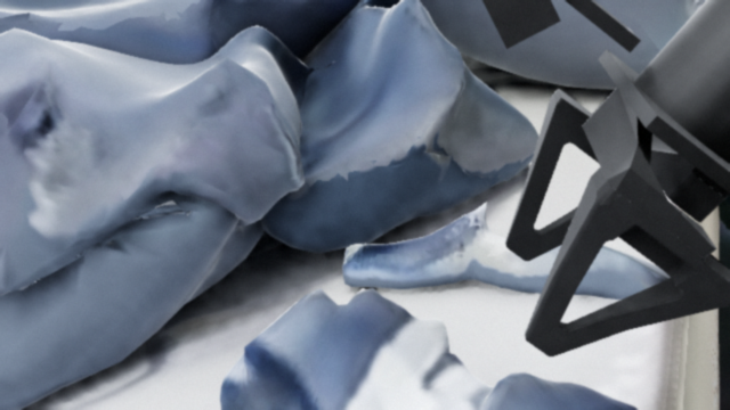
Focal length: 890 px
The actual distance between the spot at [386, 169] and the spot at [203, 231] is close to 0.16m.
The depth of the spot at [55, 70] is 0.51m.
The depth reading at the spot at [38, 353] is 0.49m.
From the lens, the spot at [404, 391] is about 0.39m away.
